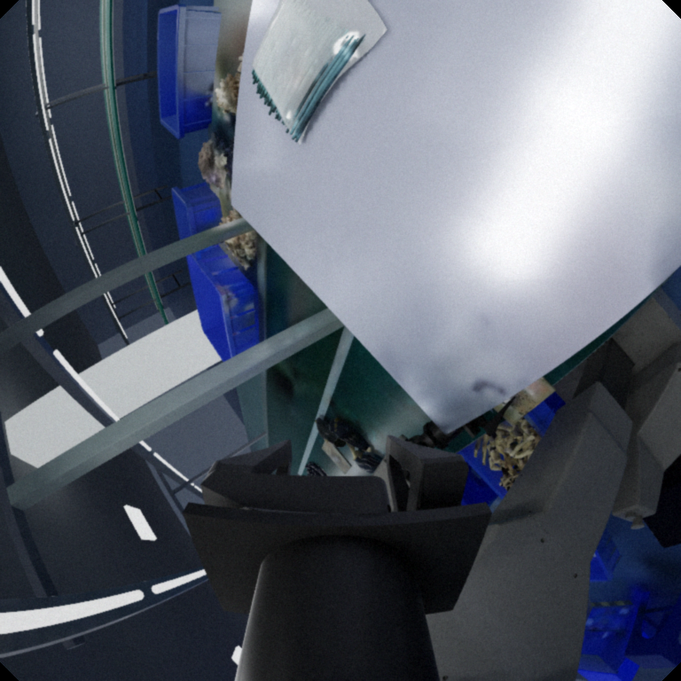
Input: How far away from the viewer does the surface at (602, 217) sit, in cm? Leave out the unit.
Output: 8.7
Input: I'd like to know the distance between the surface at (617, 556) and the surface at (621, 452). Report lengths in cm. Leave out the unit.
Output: 131.2
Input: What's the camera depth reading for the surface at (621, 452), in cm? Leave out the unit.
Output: 46.0
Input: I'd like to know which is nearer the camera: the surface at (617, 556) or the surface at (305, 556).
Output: surface at (305, 556)
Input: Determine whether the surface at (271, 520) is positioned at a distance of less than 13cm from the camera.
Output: Yes
